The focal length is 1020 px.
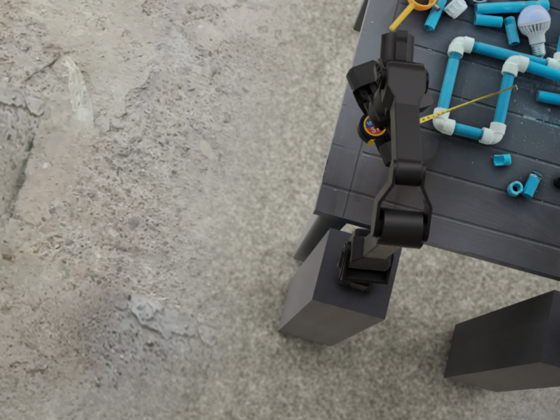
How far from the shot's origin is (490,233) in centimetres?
193.7

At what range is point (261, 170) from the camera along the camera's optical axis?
2.644 m

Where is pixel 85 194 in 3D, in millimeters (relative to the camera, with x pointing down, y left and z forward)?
(-39, 490, 2571)

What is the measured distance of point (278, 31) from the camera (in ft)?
8.937

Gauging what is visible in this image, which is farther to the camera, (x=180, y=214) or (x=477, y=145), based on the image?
(x=180, y=214)

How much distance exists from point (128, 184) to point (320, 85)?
573 mm

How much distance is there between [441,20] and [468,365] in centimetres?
83.7

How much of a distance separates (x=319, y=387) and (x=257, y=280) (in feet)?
1.014

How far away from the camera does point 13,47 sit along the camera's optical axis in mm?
2630

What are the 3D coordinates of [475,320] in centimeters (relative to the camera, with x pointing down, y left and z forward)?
(26.4, -46.7, 243.9)

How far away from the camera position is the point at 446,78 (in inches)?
77.27

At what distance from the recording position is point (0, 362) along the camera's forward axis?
2.466m

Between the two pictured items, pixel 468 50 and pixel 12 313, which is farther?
pixel 12 313

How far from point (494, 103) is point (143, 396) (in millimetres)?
1119

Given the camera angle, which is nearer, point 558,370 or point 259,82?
point 558,370

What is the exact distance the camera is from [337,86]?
2.720 metres

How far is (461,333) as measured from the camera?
2536 millimetres

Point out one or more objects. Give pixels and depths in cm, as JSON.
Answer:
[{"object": "white nut", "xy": [459, 7], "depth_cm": 198.1}, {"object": "short smooth blue pipe", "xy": [491, 19], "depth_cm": 200.2}, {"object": "white led bulb", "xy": [541, 19], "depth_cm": 196.6}, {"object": "blue pipe assembly", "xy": [513, 63], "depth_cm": 195.7}]
